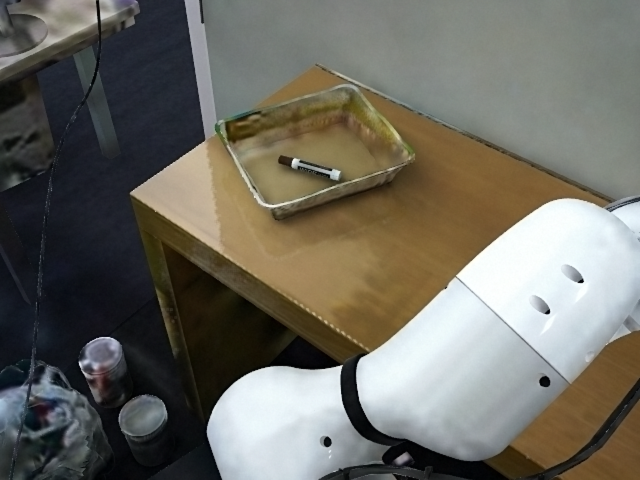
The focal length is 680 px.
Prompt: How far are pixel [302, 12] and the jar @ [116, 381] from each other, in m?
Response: 1.02 m

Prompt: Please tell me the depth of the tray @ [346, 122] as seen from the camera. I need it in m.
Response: 1.35 m

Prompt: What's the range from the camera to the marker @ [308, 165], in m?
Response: 1.24 m

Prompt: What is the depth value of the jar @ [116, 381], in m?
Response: 1.75 m

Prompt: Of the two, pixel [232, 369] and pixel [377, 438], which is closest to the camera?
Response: pixel [377, 438]

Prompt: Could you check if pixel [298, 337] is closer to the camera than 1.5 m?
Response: no

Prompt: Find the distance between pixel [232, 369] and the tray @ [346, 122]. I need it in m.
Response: 0.74 m

